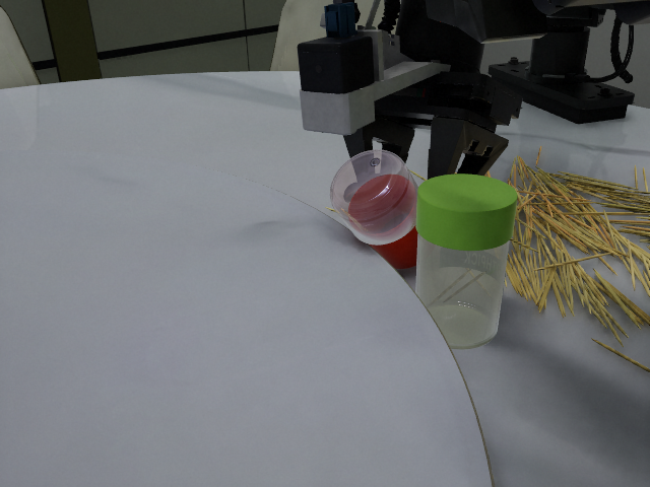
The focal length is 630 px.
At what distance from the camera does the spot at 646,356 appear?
Roughly 12.9 inches
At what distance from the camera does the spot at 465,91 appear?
Roughly 14.1 inches
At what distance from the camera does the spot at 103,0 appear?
Roughly 70.9 inches
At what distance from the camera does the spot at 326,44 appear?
Roughly 12.2 inches
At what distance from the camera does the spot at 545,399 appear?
Roughly 11.8 inches
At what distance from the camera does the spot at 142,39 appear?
Roughly 75.5 inches
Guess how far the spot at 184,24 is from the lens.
Roughly 78.5 inches
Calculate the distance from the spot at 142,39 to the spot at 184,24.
Roughly 5.9 inches
